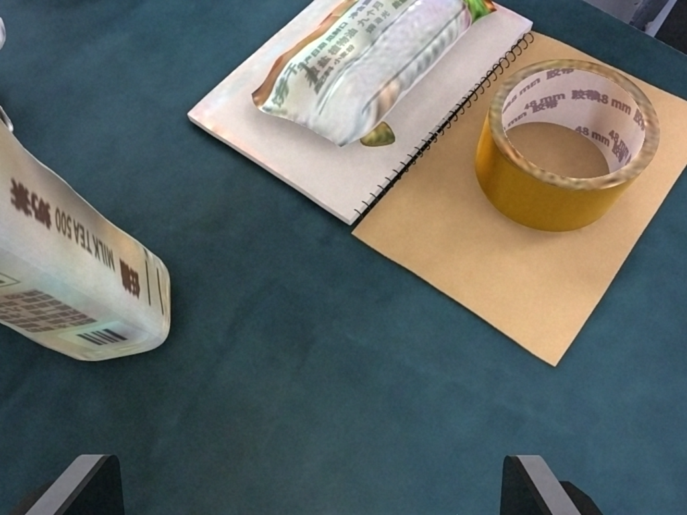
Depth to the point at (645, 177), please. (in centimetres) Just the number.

30.2

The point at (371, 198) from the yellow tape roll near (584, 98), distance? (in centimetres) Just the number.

14.4

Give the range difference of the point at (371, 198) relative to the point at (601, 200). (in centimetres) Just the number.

4.8

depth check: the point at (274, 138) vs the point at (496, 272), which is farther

point at (274, 138)

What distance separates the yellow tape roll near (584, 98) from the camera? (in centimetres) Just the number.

29.6

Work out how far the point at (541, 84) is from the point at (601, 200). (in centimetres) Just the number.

8.3

